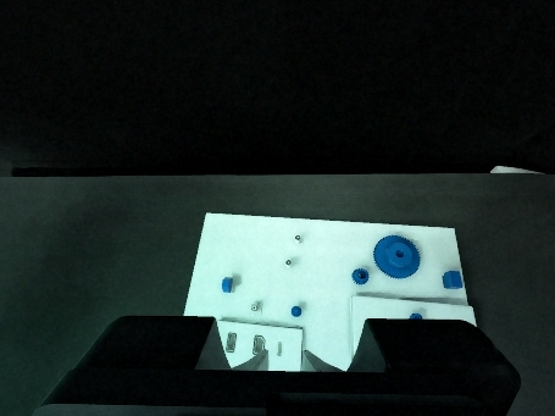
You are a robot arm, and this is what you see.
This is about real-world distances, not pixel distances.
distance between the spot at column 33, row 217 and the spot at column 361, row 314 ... 22.3 in
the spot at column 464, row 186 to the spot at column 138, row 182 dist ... 21.9 in
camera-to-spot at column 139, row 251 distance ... 16.6 in
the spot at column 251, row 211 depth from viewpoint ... 17.3 in
